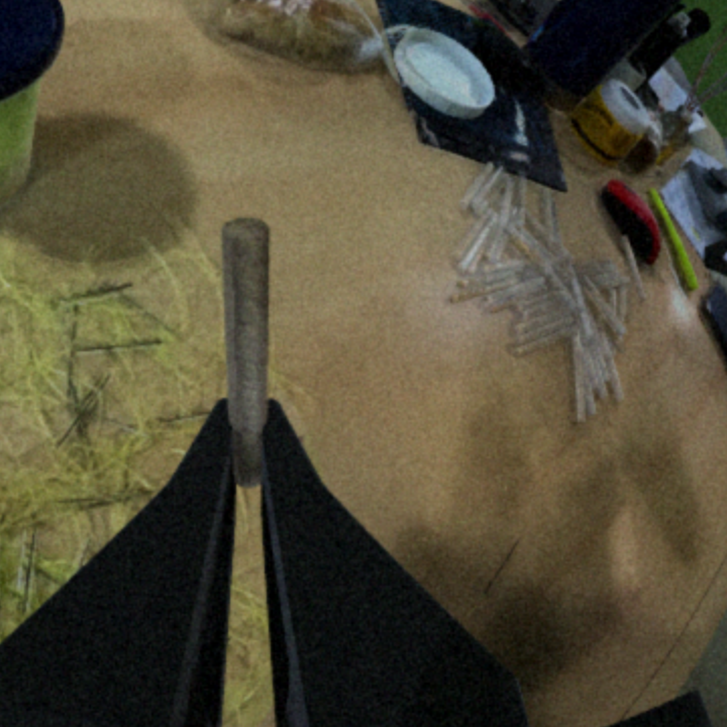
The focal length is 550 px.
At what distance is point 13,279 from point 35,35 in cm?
12.1

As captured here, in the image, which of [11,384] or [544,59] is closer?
[11,384]

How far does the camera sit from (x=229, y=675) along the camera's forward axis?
22.5cm

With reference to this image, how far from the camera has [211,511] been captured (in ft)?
0.223

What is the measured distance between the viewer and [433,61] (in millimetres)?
452

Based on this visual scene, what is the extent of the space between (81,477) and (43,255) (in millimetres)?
116

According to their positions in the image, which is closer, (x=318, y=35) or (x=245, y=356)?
(x=245, y=356)

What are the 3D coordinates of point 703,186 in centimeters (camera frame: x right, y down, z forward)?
(50.0, -22.2, 66.4)

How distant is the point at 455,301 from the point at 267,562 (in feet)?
0.947

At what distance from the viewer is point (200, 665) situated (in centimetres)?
8.3

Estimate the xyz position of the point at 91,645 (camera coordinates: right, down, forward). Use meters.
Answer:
(-0.024, 0.028, 0.043)

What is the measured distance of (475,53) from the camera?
48.9 cm

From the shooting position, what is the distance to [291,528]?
2.63 inches

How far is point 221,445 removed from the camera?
8.6cm

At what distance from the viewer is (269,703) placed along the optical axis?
0.230 metres

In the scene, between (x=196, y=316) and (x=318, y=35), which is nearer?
(x=196, y=316)

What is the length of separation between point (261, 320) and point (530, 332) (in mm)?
338
